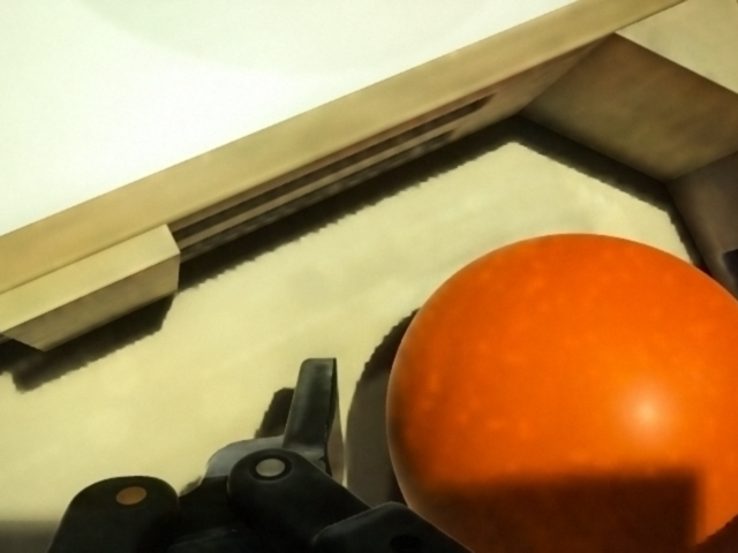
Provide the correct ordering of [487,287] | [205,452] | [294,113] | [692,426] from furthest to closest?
[294,113] → [205,452] → [487,287] → [692,426]

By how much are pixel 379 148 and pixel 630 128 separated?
66 mm

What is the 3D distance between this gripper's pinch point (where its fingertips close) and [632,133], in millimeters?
65

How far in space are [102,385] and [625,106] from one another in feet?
0.427

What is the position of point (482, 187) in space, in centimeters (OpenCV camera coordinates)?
(2.8, -2.2, 19.8)

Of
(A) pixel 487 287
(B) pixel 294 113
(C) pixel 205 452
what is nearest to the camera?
(A) pixel 487 287

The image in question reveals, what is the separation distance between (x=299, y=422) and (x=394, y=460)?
28 millimetres

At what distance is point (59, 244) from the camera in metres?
0.127

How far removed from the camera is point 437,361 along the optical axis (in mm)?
138

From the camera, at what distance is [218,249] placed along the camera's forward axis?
180 mm

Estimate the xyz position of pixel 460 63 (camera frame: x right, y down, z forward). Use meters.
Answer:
(0.017, -0.039, 0.149)

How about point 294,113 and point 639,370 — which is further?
point 294,113

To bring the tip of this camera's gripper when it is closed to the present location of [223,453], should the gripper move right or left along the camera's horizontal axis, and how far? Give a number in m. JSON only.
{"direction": "left", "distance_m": 0.058}

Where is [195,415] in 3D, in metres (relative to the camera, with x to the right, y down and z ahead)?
(-0.037, 0.030, 0.174)

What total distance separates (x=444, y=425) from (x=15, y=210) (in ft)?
0.352

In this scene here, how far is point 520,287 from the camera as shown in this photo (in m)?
0.135

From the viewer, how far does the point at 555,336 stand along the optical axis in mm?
126

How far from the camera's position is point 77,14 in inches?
7.33

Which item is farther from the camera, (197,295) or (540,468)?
(197,295)

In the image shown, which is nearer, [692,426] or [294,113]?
[692,426]

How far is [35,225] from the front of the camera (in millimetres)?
127

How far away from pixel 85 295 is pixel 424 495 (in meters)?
0.065

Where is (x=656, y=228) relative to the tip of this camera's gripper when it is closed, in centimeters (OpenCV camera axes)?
(3.9, -3.2, 3.8)

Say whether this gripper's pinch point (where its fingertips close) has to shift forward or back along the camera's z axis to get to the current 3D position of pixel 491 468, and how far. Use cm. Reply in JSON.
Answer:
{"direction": "back", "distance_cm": 4.4}

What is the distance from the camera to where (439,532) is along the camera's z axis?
0.091 m

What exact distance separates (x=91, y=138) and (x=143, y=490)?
0.331ft

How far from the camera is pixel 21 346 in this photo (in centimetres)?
16.7
